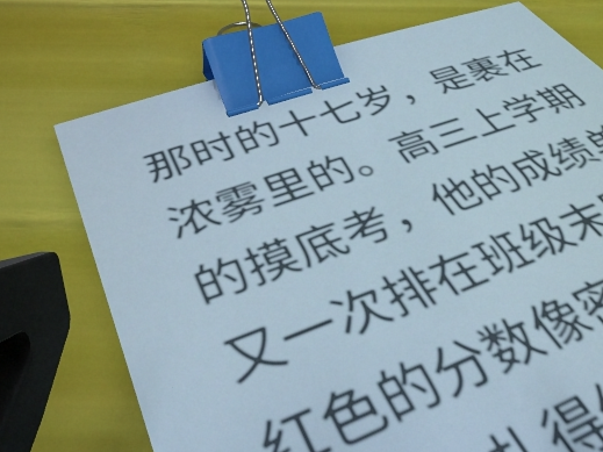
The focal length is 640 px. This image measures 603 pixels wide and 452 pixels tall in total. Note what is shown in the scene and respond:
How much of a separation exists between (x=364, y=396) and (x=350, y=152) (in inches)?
3.58

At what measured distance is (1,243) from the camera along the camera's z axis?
0.668 feet

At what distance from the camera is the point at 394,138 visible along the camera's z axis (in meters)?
0.229

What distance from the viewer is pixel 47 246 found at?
0.665 feet

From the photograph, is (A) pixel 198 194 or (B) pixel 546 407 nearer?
(B) pixel 546 407

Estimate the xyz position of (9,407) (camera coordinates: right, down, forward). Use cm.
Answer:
(-4.0, 2.5, 9.0)

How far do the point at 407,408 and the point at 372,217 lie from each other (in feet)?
0.212

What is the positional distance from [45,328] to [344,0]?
238 millimetres

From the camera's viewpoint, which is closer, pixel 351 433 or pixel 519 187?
pixel 351 433

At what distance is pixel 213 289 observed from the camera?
18.8 cm

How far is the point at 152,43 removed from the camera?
275 mm

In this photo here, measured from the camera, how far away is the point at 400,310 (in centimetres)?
18.3

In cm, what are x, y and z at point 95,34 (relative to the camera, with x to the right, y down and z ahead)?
(-8.9, -8.3, 27.9)

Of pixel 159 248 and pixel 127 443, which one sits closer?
pixel 127 443

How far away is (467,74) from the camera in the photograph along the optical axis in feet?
0.830

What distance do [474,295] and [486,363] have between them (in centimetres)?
2.2

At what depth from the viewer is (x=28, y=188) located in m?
0.219
